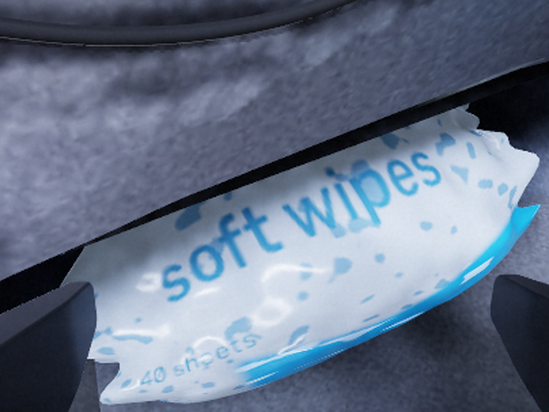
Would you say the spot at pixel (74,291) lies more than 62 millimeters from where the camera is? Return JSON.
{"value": true}
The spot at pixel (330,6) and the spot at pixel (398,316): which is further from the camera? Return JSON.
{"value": "spot at pixel (398,316)"}
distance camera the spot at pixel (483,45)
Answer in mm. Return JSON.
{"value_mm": 144}
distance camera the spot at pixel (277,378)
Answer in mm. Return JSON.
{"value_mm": 199}
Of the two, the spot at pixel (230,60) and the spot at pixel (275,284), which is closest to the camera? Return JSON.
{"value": "spot at pixel (230,60)"}
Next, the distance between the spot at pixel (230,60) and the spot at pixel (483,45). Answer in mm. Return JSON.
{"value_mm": 78}
